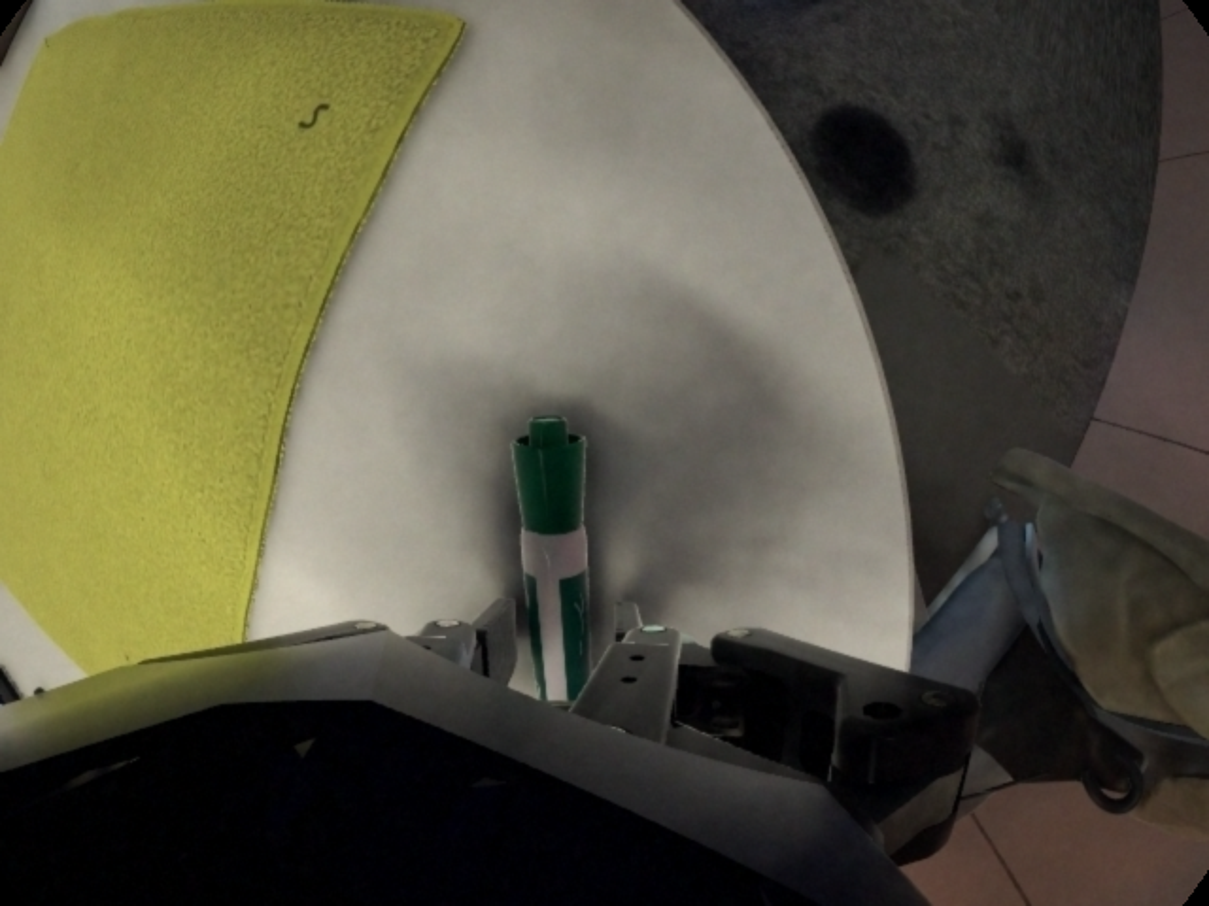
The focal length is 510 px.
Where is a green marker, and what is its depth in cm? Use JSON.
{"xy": [561, 635], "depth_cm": 13.2}
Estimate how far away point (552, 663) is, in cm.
13.5
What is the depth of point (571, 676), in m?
0.136
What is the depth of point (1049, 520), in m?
0.310
